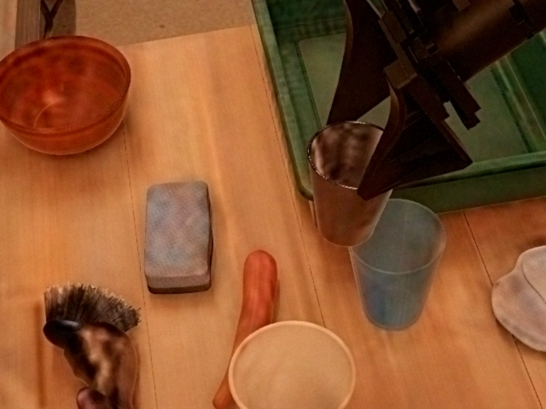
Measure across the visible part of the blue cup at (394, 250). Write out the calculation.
Real size ≈ 11.0 cm
Endpoints: (370, 321), (412, 201)
Size in the image = √((412 − 370)² + (321 − 201)²) = 127 px
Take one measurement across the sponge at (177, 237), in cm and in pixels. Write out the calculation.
Real size ≈ 6.1 cm
Endpoints: (145, 237), (213, 237)
Size in the image = 213 − 145 = 68 px
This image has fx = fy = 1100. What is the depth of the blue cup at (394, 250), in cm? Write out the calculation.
Distance from the camera = focal length × real size / size in the image = 1100 × 11.0 / 127 = 95.3 cm
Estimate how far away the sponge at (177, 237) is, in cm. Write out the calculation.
Distance from the camera = focal length × real size / size in the image = 1100 × 6.1 / 68 = 98.7 cm
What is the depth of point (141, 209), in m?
1.04
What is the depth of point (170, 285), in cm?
96.2
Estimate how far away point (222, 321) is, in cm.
95.2
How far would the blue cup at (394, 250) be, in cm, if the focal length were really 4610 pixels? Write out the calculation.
Distance from the camera = focal length × real size / size in the image = 4610 × 11.0 / 127 = 399.3 cm
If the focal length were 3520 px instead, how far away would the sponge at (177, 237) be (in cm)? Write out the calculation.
Distance from the camera = focal length × real size / size in the image = 3520 × 6.1 / 68 = 315.8 cm
